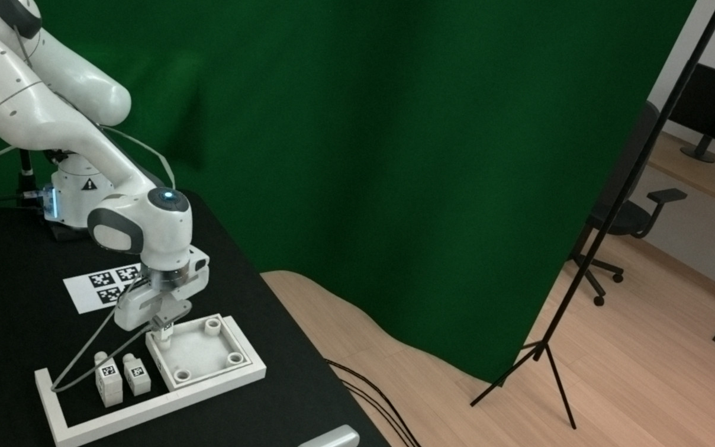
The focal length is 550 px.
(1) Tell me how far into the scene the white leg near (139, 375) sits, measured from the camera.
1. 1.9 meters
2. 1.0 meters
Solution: 2
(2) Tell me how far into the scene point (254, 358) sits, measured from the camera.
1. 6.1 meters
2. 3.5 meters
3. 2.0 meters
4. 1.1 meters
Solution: 4
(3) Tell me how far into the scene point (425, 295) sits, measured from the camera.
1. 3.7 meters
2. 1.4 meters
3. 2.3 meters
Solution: 3
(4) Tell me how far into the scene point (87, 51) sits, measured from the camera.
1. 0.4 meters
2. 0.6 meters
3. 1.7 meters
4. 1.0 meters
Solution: 3
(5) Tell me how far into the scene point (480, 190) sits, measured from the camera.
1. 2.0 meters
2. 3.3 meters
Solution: 1
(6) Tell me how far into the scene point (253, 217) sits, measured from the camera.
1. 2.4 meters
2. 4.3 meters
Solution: 1
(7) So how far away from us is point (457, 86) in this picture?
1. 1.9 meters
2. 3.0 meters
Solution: 1
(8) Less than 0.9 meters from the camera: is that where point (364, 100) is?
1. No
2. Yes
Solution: 1
